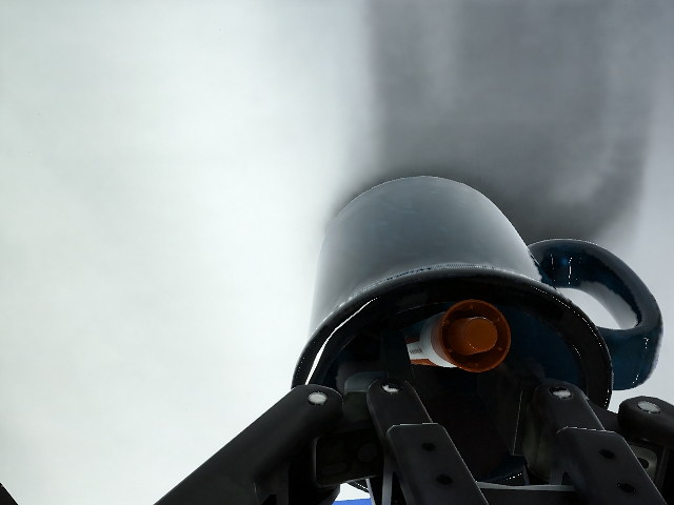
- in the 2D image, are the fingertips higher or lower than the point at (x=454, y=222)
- Lower.
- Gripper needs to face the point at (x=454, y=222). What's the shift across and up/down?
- Right: 0.005 meters, then up: 0.046 meters.
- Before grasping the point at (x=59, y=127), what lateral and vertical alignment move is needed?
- Left: 0.158 meters, then up: 0.079 meters.
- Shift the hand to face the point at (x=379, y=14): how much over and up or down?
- Left: 0.021 meters, then up: 0.120 meters.
